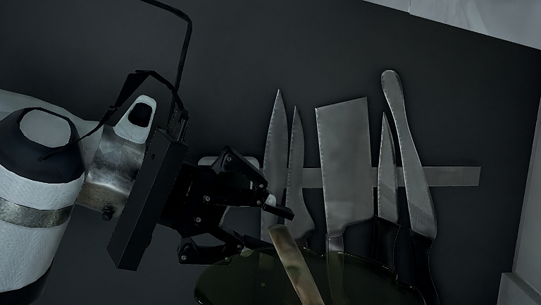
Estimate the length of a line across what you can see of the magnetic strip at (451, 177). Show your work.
Real size ≈ 3.0 cm
Edge pixels: (451, 165), (451, 186)
Apparent size = 186 - 165 = 21 px
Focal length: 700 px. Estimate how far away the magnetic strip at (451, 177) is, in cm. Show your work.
Distance from the camera = focal length · real size / apparent size = 700 · 3.0 / 21 = 100.0 cm
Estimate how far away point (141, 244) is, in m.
0.655
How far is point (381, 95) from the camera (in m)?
0.915
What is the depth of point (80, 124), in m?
0.696
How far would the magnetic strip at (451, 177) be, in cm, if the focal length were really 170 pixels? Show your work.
Distance from the camera = focal length · real size / apparent size = 170 · 3.0 / 21 = 24.3 cm
